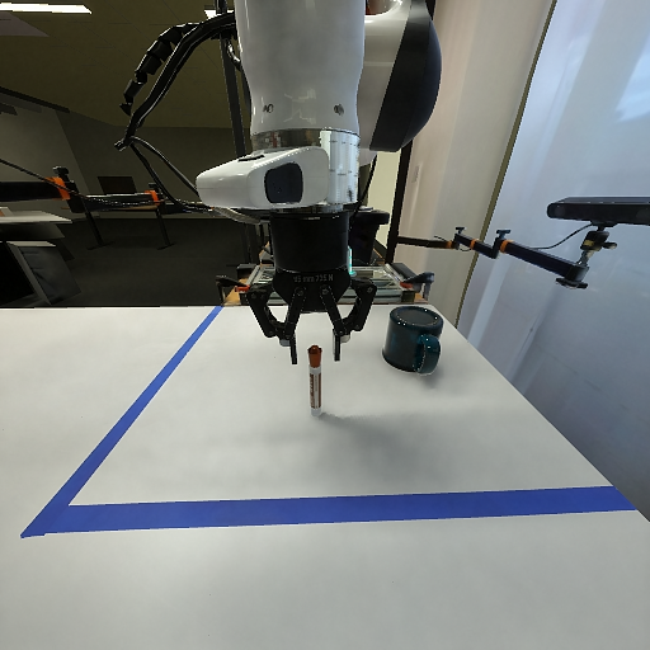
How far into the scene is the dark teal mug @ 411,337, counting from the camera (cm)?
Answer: 41.3 cm.
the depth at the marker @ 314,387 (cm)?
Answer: 32.9 cm.
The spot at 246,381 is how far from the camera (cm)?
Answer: 42.2 cm.
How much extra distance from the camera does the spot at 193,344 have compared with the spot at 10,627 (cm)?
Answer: 33.4 cm.
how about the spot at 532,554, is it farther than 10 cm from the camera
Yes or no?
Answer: Yes.
